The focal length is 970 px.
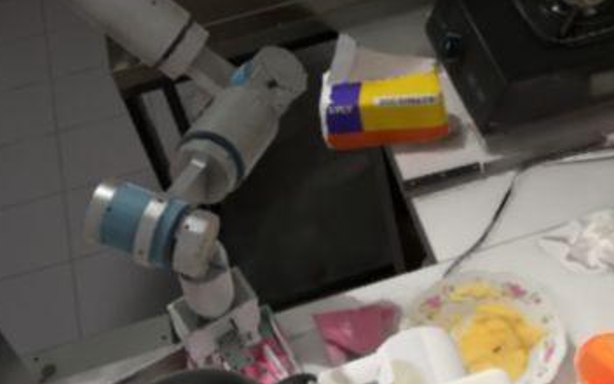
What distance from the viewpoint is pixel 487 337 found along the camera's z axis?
1159mm

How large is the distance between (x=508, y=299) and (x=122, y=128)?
2.007 m

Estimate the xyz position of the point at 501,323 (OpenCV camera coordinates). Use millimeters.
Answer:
(238, 162, 1171)

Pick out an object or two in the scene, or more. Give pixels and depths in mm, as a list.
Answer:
- gas stove (480,49): 1402 mm

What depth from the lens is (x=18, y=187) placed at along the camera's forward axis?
289.6cm

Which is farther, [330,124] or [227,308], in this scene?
[330,124]

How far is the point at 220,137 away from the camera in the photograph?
0.928m

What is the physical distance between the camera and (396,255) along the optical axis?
1914 mm

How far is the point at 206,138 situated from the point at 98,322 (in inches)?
64.61

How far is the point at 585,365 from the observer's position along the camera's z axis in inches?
41.17

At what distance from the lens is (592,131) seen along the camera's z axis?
1394mm

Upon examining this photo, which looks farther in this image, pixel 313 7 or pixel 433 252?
pixel 313 7

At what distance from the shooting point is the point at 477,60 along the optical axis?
1.409 metres

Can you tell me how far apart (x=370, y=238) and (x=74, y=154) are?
39.17 inches

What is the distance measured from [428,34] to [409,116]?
8.75 inches

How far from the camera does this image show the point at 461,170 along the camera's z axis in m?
1.368

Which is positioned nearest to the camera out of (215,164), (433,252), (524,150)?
(215,164)

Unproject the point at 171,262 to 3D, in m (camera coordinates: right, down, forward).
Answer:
(-0.116, 0.061, 0.851)
